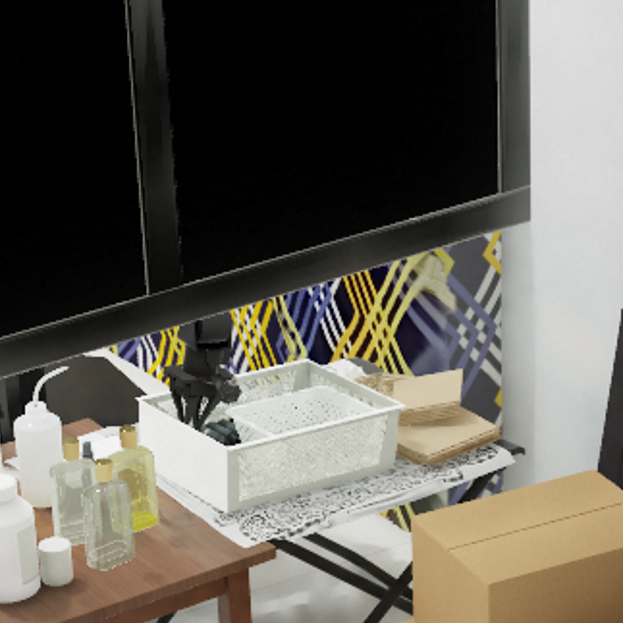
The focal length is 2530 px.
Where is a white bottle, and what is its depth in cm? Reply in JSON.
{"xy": [2, 523], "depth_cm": 373.6}
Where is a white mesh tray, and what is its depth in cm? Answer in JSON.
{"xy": [176, 444], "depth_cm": 406.8}
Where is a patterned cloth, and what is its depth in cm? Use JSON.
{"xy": [392, 485], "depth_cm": 407.1}
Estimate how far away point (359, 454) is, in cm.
413.5
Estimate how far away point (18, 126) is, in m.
2.851
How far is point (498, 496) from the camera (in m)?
3.858
